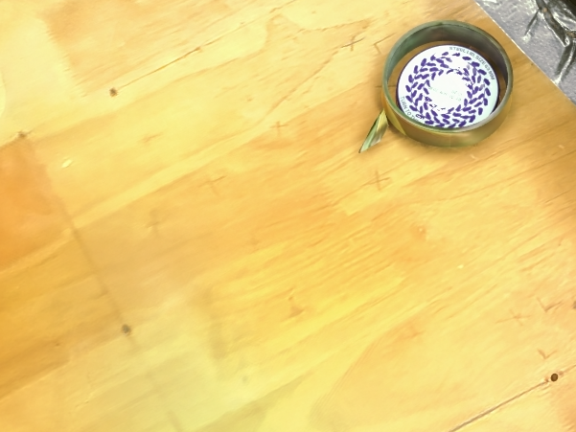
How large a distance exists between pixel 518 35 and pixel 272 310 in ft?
0.79

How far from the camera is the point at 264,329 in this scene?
1.20m

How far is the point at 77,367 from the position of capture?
1.20 metres

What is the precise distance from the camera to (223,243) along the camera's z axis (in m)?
1.22

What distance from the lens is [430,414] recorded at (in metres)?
1.17

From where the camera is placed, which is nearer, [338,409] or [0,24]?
[338,409]

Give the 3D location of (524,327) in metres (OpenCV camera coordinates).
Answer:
(0.143, 0.067, 1.187)

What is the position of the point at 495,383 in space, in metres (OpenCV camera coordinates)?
(0.124, 0.100, 1.175)

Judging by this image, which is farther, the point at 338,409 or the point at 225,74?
the point at 225,74

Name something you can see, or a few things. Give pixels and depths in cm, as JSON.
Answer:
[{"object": "hollow ring", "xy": [410, 37], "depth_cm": 124.1}]

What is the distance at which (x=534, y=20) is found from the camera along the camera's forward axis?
1.26 metres

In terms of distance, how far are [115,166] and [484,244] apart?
239 mm

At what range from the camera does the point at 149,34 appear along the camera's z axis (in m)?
1.28

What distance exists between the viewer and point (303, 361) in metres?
1.19

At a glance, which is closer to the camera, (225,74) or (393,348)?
(393,348)

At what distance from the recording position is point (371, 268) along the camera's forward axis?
1209mm

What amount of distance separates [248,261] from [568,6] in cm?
26.3

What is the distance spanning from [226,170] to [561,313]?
9.00 inches
